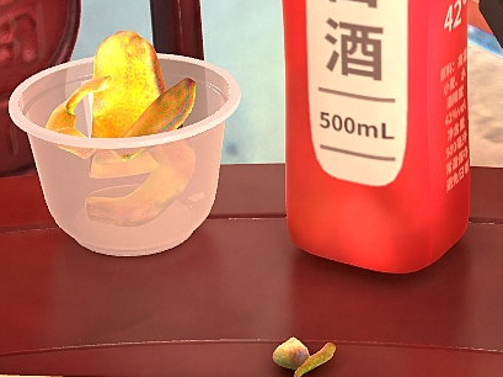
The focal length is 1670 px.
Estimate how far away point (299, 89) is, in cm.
80.4
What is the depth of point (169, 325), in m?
0.794
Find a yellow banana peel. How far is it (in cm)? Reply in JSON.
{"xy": [129, 67], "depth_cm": 89.4}
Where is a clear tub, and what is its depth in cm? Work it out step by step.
Pixel: (95, 198)
Edges: (34, 160), (221, 150)
Apparent size = sqrt((221 - 34)**2 + (160 - 150)**2) = 187 px
Real size ~ 9.5 cm
Depth = focal length * real size / apparent size = 1670 * 9.5 / 187 = 84.8 cm
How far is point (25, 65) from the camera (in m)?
1.459
